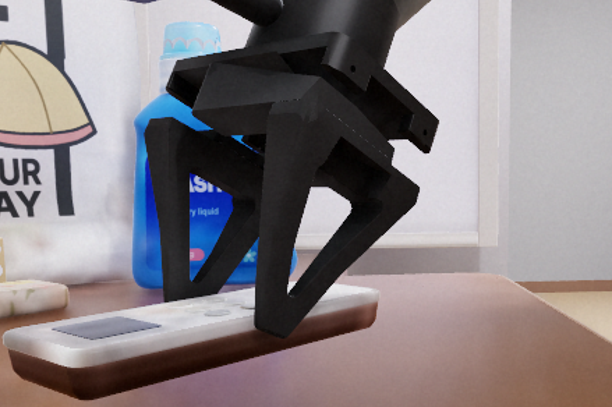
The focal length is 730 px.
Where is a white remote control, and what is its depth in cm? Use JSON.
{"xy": [113, 363], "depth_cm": 21.9}
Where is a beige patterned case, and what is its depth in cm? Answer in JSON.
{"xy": [43, 293], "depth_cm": 56.4}
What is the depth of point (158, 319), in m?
0.26
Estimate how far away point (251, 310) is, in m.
0.27
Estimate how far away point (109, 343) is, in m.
0.22
